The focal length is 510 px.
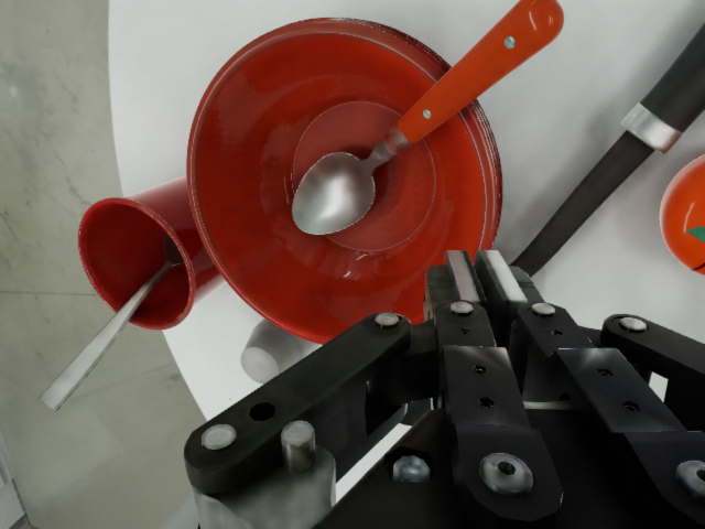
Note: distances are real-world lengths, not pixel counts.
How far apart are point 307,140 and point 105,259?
0.160 metres

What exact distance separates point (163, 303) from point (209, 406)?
0.151 metres

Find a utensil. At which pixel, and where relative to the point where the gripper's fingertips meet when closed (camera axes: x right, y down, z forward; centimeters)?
(100, 344), offset (-19.6, 4.6, 15.5)

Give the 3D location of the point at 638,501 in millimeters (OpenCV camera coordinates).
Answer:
(40, 33, 72)

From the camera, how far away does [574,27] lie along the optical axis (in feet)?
0.814

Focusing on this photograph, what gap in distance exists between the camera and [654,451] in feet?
0.237

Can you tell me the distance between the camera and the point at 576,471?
80 millimetres

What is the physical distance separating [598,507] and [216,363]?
0.398m

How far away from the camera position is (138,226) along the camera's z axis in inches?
14.35

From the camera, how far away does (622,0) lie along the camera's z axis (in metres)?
0.237

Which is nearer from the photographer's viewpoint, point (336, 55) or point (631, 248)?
point (336, 55)

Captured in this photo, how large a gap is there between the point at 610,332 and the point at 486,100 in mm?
193

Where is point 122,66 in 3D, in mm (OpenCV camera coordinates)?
(-159, -137, 356)

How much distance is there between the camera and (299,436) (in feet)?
0.279

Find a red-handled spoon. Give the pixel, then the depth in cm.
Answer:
[528, 30], 16.5 cm

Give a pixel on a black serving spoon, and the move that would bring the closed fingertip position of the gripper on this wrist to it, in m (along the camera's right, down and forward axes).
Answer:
(658,125), offset (0.095, -0.065, 0.056)

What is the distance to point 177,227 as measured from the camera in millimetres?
300

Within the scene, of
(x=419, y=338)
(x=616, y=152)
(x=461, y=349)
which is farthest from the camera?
(x=616, y=152)

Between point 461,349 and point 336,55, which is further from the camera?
point 336,55

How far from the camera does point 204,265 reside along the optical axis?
1.023 ft
